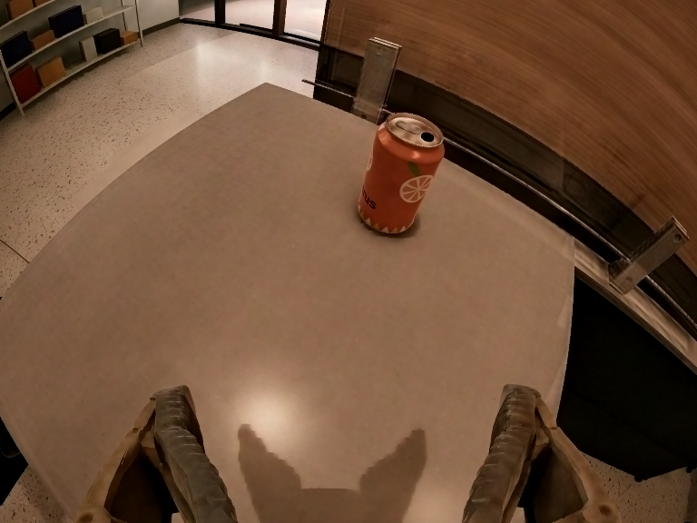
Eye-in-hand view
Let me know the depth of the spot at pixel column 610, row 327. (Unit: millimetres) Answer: Roughly 562 millimetres.
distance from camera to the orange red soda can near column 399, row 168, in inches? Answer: That's 10.4 inches.
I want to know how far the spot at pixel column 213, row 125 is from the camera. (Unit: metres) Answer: Looks like 0.406 metres.
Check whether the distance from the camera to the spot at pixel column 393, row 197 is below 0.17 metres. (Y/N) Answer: N
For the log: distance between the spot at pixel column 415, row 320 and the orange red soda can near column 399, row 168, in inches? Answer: I get 5.6 inches.
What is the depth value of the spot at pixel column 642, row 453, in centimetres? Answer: 78.0 centimetres or so.
